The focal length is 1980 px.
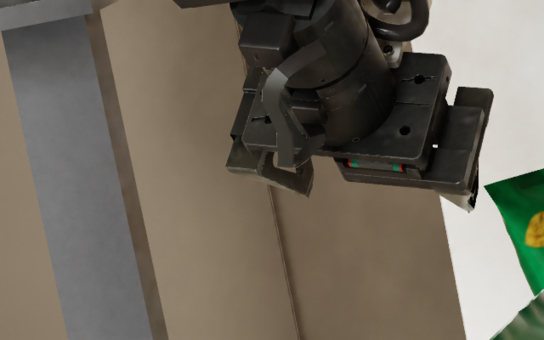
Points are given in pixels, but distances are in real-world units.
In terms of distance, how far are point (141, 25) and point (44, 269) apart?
21.8 centimetres

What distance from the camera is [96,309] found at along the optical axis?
3.888ft

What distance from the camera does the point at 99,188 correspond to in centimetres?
117.3

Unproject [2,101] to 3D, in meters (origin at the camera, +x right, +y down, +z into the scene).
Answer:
(-0.219, -0.056, 1.609)

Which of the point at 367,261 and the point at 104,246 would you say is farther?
the point at 367,261

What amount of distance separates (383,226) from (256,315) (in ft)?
0.419

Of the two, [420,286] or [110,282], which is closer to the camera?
[110,282]

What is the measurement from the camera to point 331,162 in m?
1.604

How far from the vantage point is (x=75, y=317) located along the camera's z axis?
1187mm

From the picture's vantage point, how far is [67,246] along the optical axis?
1.180 metres

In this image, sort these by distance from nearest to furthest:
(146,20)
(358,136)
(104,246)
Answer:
(358,136) → (104,246) → (146,20)

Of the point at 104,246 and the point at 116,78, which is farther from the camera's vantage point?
the point at 116,78

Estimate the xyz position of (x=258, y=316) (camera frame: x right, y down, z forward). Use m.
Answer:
(-0.011, 0.120, 1.620)

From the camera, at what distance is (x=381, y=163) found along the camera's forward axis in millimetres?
1018

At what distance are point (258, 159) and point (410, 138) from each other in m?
0.096

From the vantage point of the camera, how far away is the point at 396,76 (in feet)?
3.384

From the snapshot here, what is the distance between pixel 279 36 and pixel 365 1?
127 mm

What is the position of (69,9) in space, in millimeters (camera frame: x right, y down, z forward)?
(-110, -87, 1070)

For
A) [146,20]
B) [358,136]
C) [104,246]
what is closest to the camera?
[358,136]

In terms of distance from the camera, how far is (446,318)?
5.304 feet

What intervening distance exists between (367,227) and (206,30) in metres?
0.207

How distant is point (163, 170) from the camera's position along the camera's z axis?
5.271 ft

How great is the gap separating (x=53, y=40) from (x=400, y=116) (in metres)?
0.246
